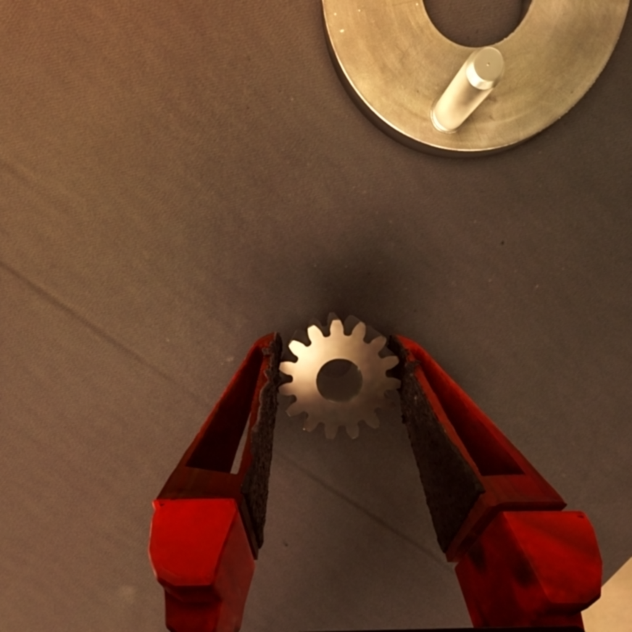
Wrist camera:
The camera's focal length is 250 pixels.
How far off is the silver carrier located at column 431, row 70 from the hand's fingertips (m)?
0.132 m.

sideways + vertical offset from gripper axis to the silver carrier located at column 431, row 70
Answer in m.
Right: 0.044 m and up: 0.102 m.

